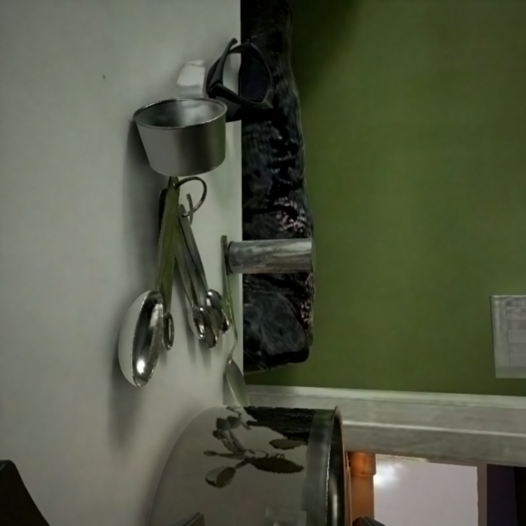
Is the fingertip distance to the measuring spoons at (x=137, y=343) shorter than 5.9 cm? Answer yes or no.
No
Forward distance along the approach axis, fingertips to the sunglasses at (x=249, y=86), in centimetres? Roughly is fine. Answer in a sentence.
The remaining forward travel before the fingers are even with the sunglasses at (x=249, y=86) is 37 cm.
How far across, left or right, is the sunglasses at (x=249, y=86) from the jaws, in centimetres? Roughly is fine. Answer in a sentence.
I need to move sideways to line up with the sunglasses at (x=249, y=86), and the move is 4 cm to the left.
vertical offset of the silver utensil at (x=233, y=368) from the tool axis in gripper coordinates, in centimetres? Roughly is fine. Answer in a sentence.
The up/down offset of the silver utensil at (x=233, y=368) from the tool axis, in the gripper's own frame, is 9 cm down.
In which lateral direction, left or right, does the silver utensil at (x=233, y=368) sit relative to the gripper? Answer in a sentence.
From the hand's current position, the silver utensil at (x=233, y=368) is to the left.
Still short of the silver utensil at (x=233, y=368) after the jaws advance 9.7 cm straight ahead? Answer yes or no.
Yes
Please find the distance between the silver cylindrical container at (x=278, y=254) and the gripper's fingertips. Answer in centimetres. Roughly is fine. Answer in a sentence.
The Euclidean distance from the gripper fingertips to the silver cylindrical container at (x=278, y=254) is 26 cm.
